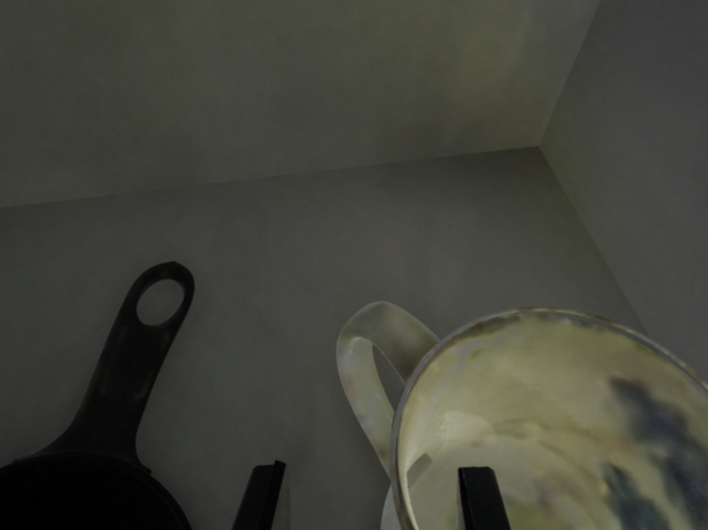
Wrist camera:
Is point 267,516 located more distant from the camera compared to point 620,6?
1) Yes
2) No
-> 2
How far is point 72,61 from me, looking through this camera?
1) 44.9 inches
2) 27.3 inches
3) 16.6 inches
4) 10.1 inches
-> 4
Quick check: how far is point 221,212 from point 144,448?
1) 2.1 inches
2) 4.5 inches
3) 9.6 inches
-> 2
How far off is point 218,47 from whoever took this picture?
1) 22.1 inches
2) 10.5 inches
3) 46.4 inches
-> 2
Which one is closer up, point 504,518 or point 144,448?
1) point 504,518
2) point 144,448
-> 1
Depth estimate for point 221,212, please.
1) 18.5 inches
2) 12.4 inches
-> 2
